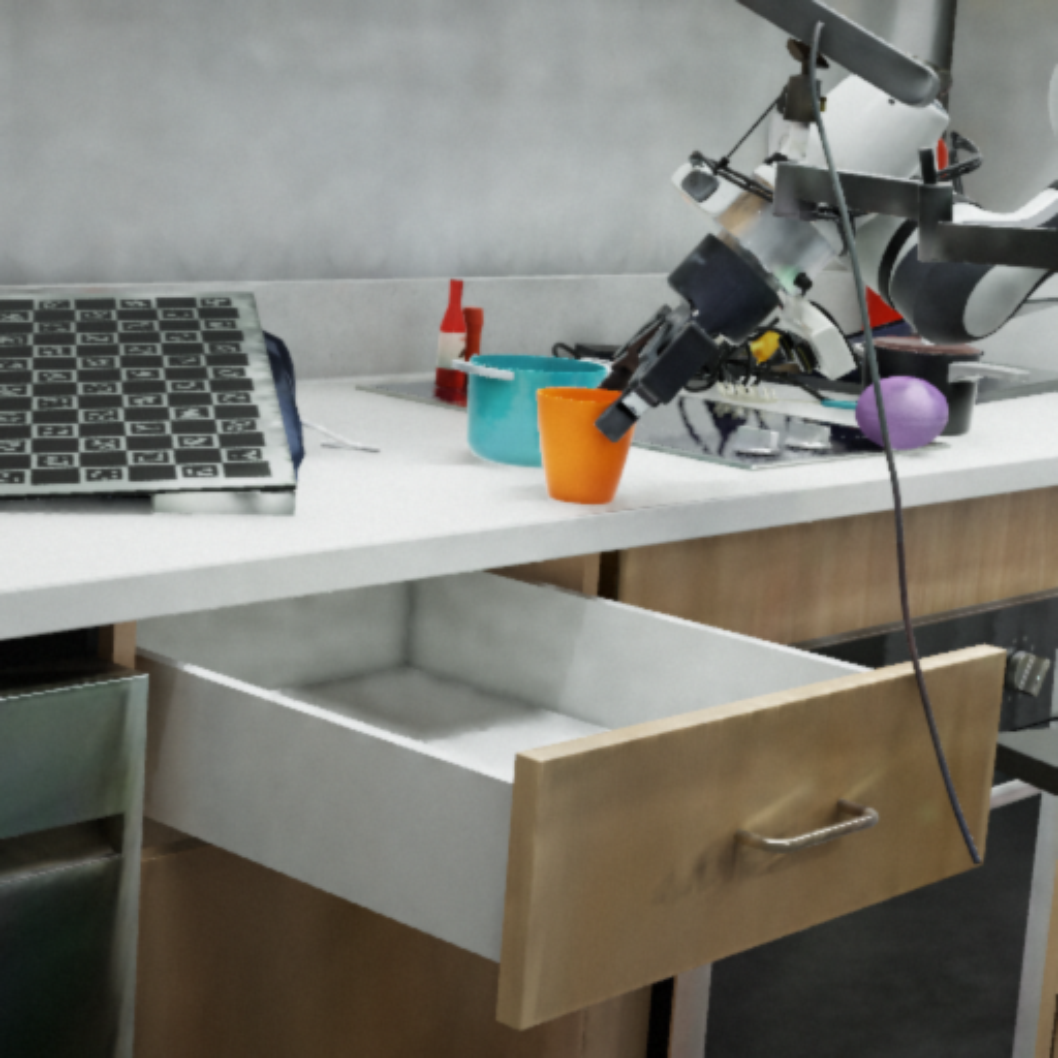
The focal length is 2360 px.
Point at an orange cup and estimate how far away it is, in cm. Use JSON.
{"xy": [598, 470], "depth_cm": 174.9}
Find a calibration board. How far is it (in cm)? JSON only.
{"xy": [149, 381], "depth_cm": 176.9}
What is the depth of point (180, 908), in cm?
151.4
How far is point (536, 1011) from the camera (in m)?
1.258
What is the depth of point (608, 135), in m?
2.612
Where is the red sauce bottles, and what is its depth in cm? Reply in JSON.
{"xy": [447, 379], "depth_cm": 231.9}
